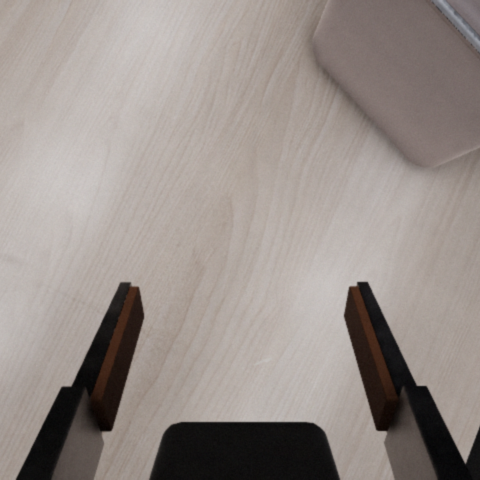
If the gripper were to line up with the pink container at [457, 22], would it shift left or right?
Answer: right
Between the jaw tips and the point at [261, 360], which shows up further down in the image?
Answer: the point at [261, 360]
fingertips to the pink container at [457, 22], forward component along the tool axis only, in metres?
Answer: 0.122 metres
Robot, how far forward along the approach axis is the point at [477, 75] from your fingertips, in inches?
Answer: 4.9 inches
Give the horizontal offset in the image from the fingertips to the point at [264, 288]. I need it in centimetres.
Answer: right: 1.5 centimetres
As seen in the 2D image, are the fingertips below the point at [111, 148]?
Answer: yes
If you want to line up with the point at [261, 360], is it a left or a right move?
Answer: right
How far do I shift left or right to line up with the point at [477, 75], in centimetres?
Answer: right: 12.7 centimetres
